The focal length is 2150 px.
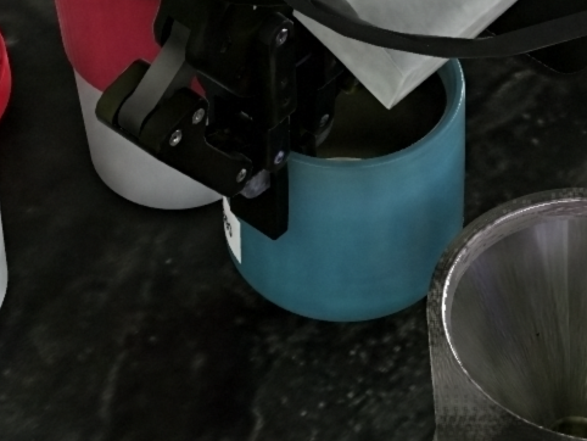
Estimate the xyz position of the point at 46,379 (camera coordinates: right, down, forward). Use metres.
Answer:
(-0.088, 0.057, 0.771)

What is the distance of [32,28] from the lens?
0.891 meters

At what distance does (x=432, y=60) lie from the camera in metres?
0.545

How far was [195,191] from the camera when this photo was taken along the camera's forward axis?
81.6 cm

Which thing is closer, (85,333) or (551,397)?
(551,397)

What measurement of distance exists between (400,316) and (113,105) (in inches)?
7.38

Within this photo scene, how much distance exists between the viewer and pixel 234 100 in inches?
26.82

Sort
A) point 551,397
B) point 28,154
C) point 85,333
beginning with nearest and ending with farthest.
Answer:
point 551,397, point 85,333, point 28,154

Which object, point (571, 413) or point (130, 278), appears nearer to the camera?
point (571, 413)

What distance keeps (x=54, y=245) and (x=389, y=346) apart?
13.4cm

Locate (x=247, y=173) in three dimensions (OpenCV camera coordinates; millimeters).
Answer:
(-15, -15, 684)

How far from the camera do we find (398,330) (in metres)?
0.786

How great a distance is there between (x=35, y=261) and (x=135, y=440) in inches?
3.62

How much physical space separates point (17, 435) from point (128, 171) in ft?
0.376

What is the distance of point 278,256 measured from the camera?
0.744 m

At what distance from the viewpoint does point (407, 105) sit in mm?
776

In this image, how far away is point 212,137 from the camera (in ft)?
2.256

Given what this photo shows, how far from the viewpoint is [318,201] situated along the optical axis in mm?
717

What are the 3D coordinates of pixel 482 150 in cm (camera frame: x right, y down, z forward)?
(7.4, -2.7, 84.6)

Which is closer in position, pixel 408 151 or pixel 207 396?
pixel 408 151

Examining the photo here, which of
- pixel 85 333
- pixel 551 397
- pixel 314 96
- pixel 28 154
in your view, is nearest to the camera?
pixel 314 96

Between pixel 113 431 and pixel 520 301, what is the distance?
151 millimetres
